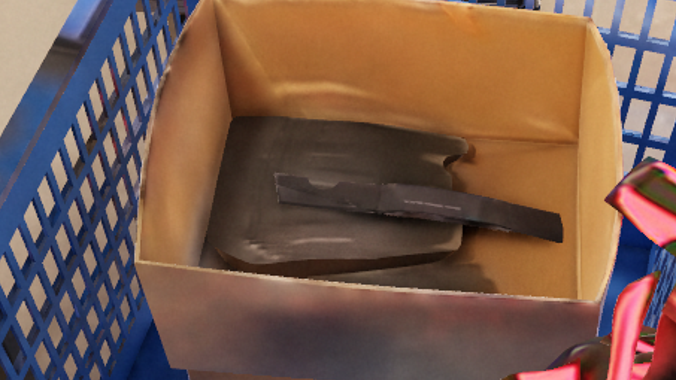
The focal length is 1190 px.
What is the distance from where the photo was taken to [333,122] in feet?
4.21

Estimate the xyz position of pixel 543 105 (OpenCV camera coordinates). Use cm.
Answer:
(21.3, -8.8, 123.7)

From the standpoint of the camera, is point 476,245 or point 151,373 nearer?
point 476,245

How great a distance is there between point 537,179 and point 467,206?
0.10 meters

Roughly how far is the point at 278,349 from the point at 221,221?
177mm

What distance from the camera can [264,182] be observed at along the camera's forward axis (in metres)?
1.23

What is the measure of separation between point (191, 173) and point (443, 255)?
10.44 inches

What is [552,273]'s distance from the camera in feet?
3.90

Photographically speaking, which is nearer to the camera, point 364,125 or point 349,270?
point 349,270

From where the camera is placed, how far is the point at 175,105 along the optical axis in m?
1.12

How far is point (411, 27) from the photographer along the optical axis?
117.9 cm

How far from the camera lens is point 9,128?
103.3 cm

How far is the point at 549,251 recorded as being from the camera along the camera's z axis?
3.955 ft

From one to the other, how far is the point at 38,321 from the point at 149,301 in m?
0.16

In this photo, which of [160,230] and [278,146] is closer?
[160,230]

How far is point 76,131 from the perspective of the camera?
1120 millimetres

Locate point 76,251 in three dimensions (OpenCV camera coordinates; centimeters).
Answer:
(-26.2, 6.1, 118.2)

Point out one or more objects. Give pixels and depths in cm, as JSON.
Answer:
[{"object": "black strips", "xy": [370, 239], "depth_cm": 119.4}, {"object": "black strip", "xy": [470, 206], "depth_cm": 121.0}]
